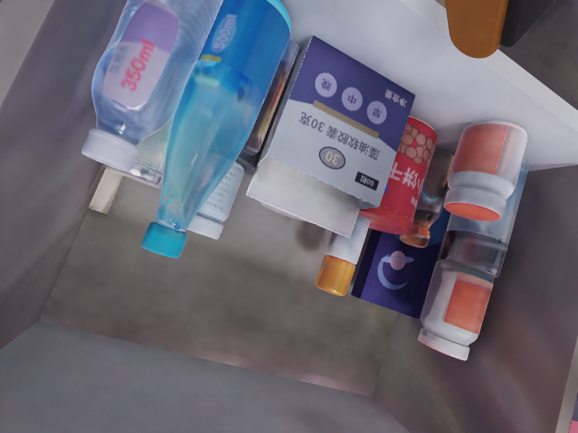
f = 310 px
Q1. Estimate the distance from the camera to the clear bottle seen at x=146, y=41. [metres]
A1. 0.203m

Q2. Compute the depth of the white jar seen at x=454, y=294 in camera coordinates. [metres]
A2. 0.342m

Q3. how far is it the clear bottle seen at x=146, y=41 to the small orange lidded jar seen at x=491, y=149
[metres]
A3. 0.305m

Q4. Can you tell how far the small orange lidded jar seen at x=491, y=149 is from the camera in metres?
A4. 0.300m

